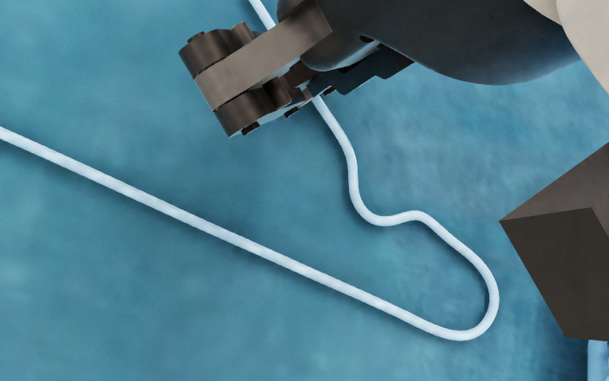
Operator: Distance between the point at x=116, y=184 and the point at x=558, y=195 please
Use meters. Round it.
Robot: ~0.17 m
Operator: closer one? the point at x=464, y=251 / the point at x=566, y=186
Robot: the point at x=566, y=186
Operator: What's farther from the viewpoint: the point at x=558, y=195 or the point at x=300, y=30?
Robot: the point at x=300, y=30
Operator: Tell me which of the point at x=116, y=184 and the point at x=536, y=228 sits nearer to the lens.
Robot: the point at x=536, y=228
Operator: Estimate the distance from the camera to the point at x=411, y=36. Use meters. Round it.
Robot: ~0.15 m
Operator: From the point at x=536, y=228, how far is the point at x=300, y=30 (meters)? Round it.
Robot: ~0.08 m
